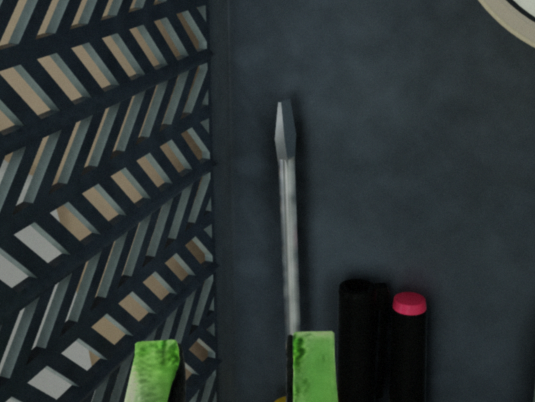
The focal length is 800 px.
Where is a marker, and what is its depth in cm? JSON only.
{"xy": [359, 297], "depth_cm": 22.8}
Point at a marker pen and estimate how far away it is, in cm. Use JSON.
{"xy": [408, 308], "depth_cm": 22.5}
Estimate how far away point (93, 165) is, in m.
0.188
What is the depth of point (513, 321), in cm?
22.6
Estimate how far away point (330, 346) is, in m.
0.143
